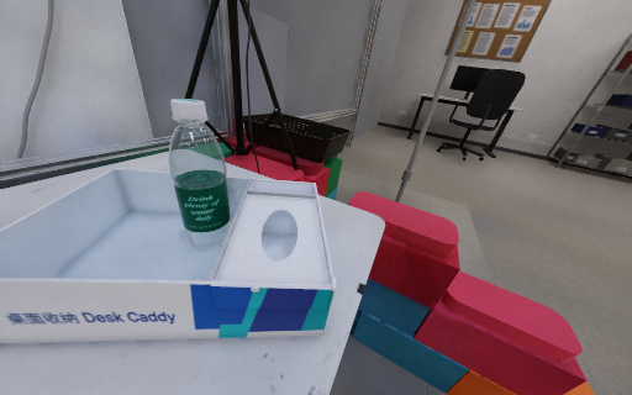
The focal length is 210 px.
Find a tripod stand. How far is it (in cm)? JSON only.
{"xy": [233, 21], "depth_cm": 56.3}
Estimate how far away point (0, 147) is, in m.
0.47
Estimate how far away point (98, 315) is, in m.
0.18
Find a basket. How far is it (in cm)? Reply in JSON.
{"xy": [326, 143], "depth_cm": 75.6}
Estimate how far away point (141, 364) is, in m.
0.18
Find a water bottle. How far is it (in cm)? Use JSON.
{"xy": [203, 162], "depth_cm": 23.9}
